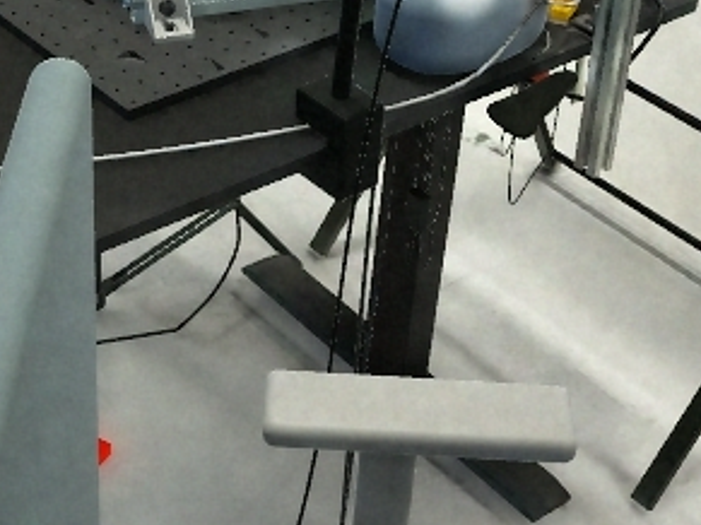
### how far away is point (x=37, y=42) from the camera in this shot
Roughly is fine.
1.6 meters

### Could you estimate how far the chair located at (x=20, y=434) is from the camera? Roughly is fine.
0.8 meters

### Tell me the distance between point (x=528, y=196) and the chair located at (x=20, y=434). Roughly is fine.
2.0 meters

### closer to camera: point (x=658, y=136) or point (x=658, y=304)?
point (x=658, y=304)

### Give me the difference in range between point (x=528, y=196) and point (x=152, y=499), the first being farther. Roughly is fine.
0.6 meters

